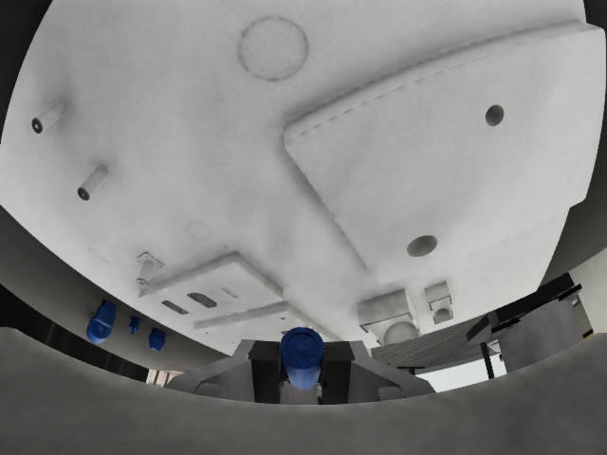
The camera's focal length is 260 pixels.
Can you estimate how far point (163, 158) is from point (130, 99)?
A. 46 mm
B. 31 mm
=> B
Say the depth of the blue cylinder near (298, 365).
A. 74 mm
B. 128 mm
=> A
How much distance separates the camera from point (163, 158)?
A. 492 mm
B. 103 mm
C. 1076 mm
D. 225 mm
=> B
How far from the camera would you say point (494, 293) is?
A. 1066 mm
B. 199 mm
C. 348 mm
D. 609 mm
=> B
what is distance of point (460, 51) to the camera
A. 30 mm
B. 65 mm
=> B
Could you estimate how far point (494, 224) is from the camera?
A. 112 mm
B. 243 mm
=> A
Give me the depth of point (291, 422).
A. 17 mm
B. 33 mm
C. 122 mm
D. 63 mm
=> B
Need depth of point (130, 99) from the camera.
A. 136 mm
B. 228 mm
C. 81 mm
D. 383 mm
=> C
